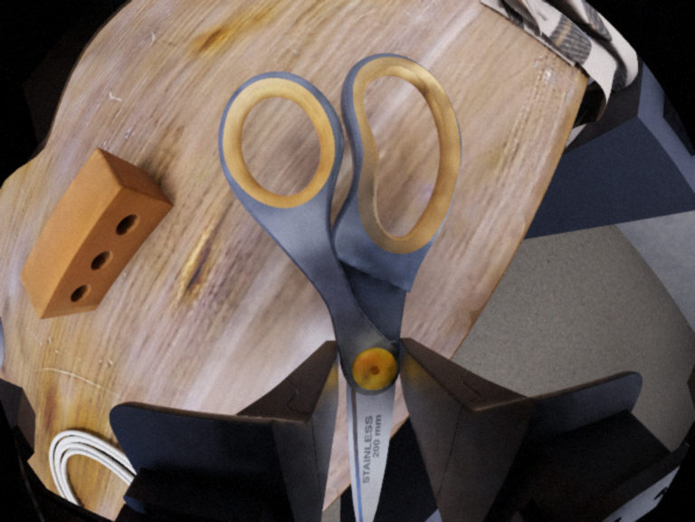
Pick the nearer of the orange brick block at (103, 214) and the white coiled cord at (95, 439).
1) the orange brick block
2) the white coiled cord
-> 1
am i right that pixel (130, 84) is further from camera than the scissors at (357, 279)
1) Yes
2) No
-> 1
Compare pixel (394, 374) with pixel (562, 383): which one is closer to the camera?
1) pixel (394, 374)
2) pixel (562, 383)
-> 1
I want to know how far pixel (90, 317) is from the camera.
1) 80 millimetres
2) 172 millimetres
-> 2
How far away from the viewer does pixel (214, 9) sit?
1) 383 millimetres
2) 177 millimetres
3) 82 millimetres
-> 2
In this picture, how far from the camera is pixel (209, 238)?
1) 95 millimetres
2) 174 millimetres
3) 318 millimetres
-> 2
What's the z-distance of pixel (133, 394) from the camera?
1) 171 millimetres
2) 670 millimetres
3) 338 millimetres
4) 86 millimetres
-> 1
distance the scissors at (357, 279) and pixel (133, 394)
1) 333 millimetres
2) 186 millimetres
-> 2
